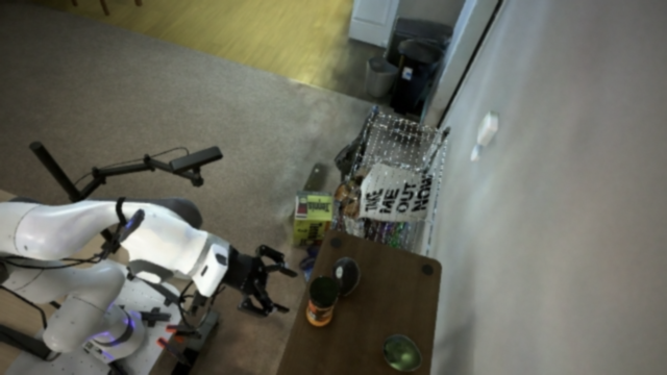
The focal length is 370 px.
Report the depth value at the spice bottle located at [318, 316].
Around 29.1 inches.
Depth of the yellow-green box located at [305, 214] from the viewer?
Around 88.2 inches.
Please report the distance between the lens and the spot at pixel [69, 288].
Around 38.6 inches.
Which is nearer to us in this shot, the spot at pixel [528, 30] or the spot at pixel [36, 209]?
The spot at pixel [36, 209].
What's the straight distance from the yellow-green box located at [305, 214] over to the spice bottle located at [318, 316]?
Around 59.5 inches.
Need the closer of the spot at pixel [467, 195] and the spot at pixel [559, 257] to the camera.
The spot at pixel [559, 257].
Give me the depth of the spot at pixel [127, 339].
Around 49.4 inches.
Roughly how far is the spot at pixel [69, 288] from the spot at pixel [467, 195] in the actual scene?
Around 48.4 inches.
